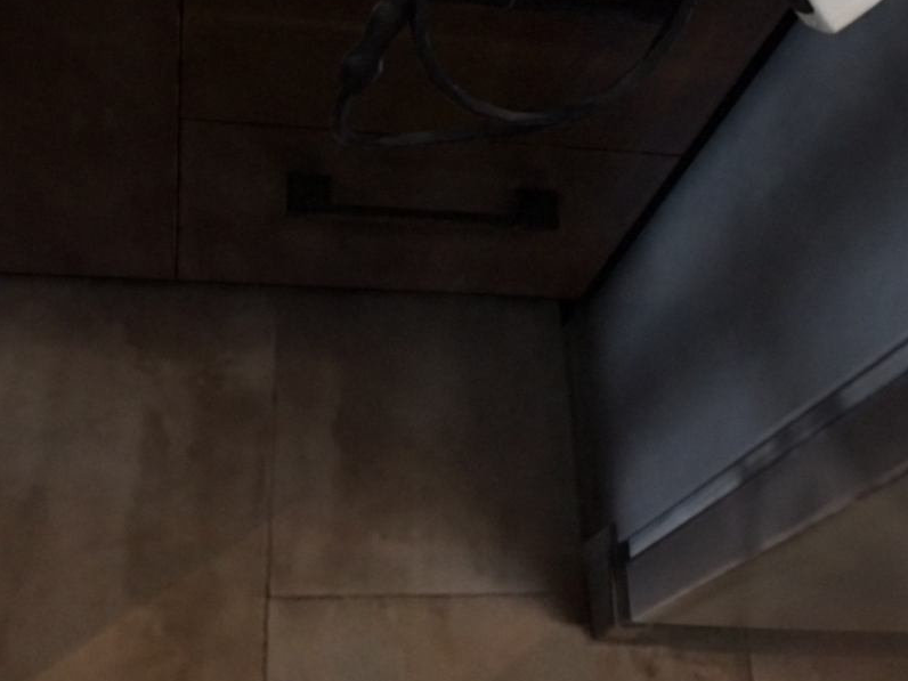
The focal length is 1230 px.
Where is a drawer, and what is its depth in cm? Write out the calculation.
Location: (402, 220)
Edge pixels: (179, 198), (628, 231)
Span in the image = sqrt((628 - 179)^2 + (231 - 198)^2) = 450 px
Actual span: about 38.5 cm
Depth = focal length * actual span / span in the image = 1230 * 38.5 / 450 = 105.2 cm
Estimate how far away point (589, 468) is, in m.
1.232
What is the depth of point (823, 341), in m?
0.763
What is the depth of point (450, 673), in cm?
110.6
